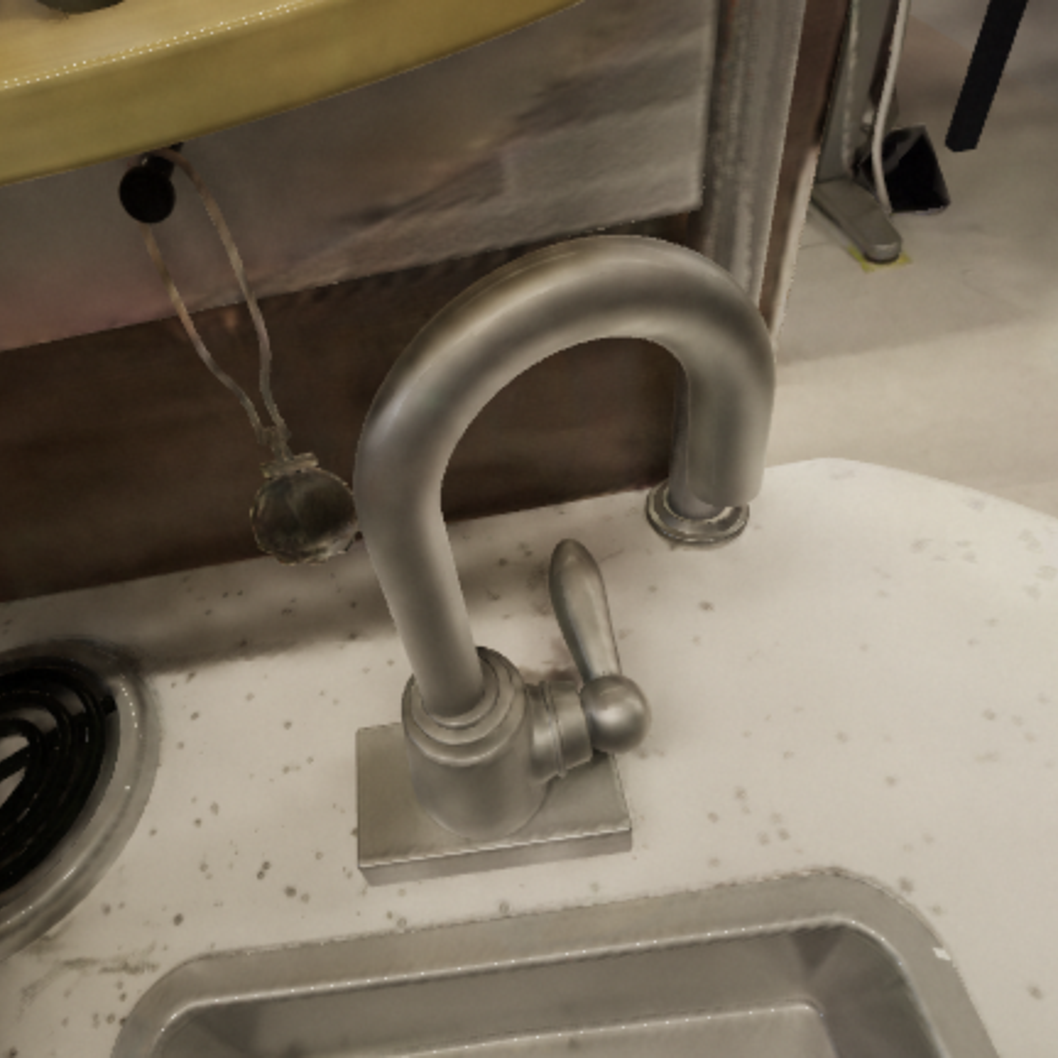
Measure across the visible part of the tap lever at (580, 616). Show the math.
Physical span: about 7.4 cm
Edges: (563, 539), (612, 753)
Span in pixels = sqrt((612 - 563)^2 + (753 - 539)^2) = 220 px
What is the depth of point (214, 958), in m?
0.247
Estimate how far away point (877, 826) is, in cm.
24.2
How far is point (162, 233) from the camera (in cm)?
22.2
